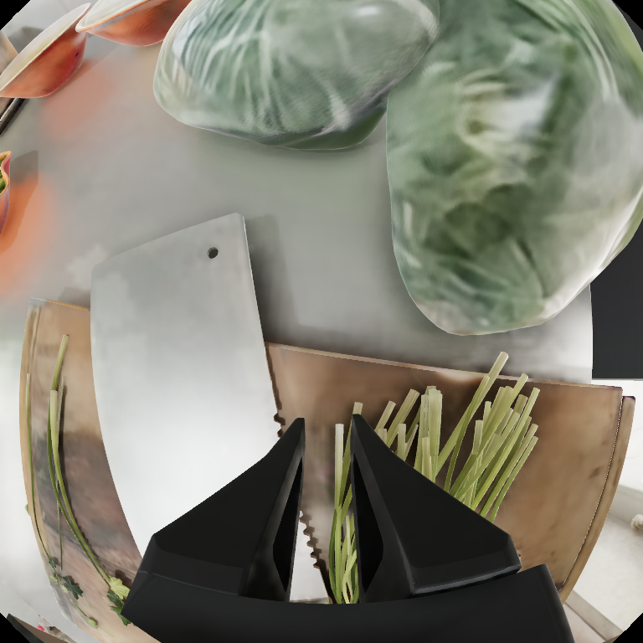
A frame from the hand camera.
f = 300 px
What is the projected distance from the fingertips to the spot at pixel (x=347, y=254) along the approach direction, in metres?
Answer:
0.077 m
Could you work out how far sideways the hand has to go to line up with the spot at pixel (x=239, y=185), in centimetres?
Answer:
left by 5.6 cm
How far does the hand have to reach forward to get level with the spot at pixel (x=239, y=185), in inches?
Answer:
4.0 in
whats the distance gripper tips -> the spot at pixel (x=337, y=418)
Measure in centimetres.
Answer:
1.4 cm
